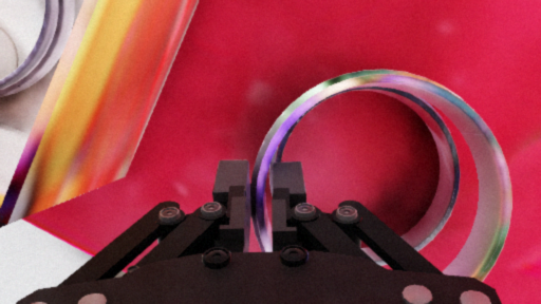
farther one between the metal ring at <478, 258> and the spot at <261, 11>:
The spot at <261, 11>
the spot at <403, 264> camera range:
130 millimeters
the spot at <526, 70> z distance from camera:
251 millimeters
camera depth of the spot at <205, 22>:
250 millimeters
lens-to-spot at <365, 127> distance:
253 millimeters
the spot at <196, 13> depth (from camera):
250 millimeters
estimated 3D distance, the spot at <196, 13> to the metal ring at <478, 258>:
144 millimeters
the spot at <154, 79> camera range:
230 millimeters
